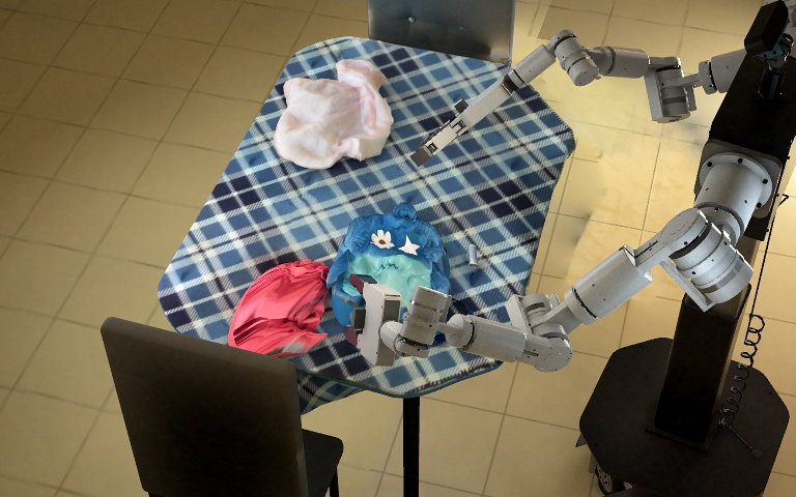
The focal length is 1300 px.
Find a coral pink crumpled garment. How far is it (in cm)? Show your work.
Pixel: (276, 295)
Opposite edges: (237, 305), (324, 309)
Size in the image = √((324 - 237)² + (309 - 305)²) = 87 px
Real size ≈ 20.4 cm
Depth = focal length · real size / size in the image = 1300 · 20.4 / 87 = 304.8 cm
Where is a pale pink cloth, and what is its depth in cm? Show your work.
Pixel: (341, 114)
Opposite edges: (277, 123), (388, 104)
Size in the image = √((388 - 277)² + (123 - 104)²) = 113 px
Real size ≈ 29.6 cm
Depth = focal length · real size / size in the image = 1300 · 29.6 / 113 = 340.5 cm
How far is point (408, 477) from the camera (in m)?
3.39
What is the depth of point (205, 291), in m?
3.08
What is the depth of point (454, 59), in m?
3.67
